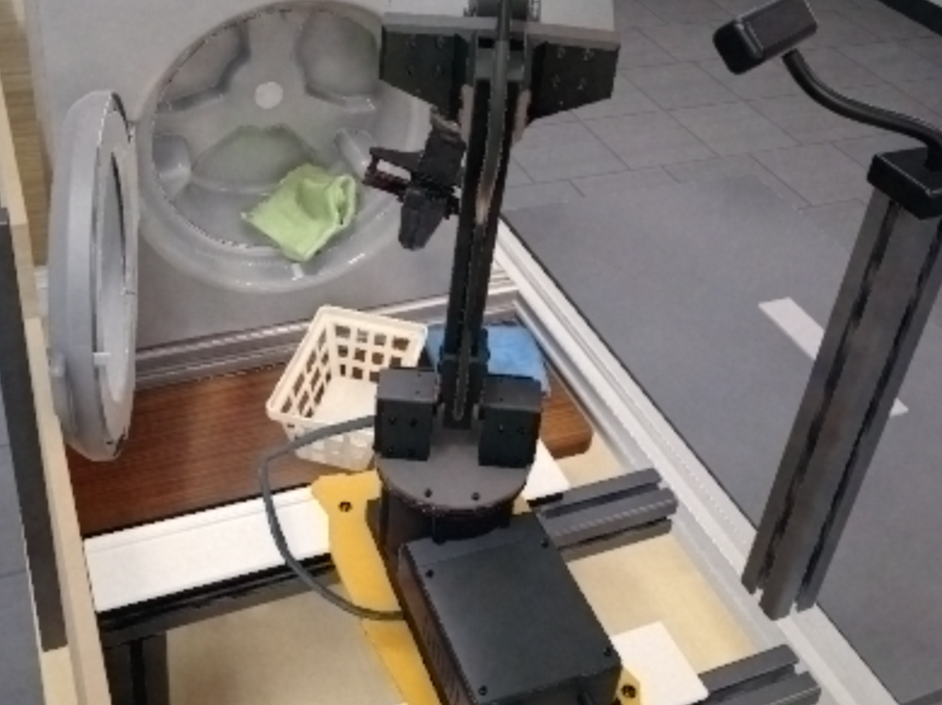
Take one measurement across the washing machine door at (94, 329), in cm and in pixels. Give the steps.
True span ≈ 23.2 cm
Endpoints: (94, 91), (94, 461)
Span in pixels = 461 − 91 = 370 px
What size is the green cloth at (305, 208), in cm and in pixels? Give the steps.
True span ≈ 8.4 cm
Endpoints: (272, 238), (343, 176)
Span in pixels = √((343 − 272)² + (238 − 176)²) = 94 px
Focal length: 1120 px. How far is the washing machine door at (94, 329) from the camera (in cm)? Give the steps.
Depth = focal length × true span ÷ span in pixels = 1120 × 23.2 ÷ 370 = 70.2 cm
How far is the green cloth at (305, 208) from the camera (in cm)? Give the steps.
Depth = focal length × true span ÷ span in pixels = 1120 × 8.4 ÷ 94 = 100.1 cm
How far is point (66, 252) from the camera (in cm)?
64.1
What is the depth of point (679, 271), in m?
1.448
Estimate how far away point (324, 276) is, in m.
1.006
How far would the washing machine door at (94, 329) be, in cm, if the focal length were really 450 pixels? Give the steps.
Depth = focal length × true span ÷ span in pixels = 450 × 23.2 ÷ 370 = 28.2 cm
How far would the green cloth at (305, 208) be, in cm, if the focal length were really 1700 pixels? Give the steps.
Depth = focal length × true span ÷ span in pixels = 1700 × 8.4 ÷ 94 = 151.9 cm
